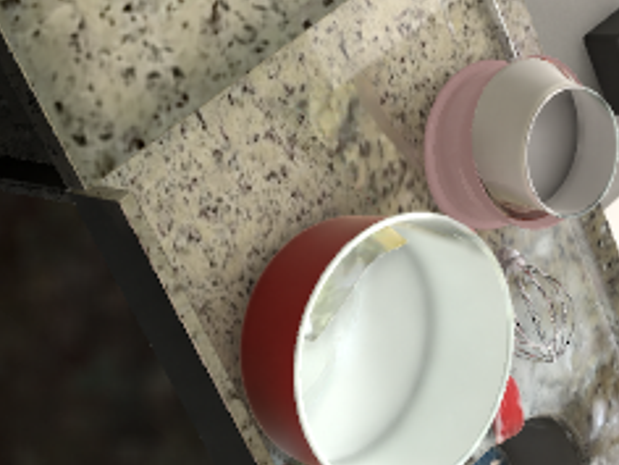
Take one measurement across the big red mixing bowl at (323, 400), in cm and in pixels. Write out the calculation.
Actual span ≈ 31.7 cm
Opposite edges: (238, 357), (510, 357)
Span in the image = 510 − 238 = 272 px
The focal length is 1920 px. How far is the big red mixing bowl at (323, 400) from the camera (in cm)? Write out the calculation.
Distance from the camera = focal length × actual span / span in the image = 1920 × 31.7 / 272 = 223.8 cm
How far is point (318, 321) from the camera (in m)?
2.130
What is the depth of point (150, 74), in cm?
193.5
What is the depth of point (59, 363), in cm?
277.9
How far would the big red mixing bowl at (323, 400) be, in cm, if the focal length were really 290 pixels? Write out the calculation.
Distance from the camera = focal length × actual span / span in the image = 290 × 31.7 / 272 = 33.8 cm
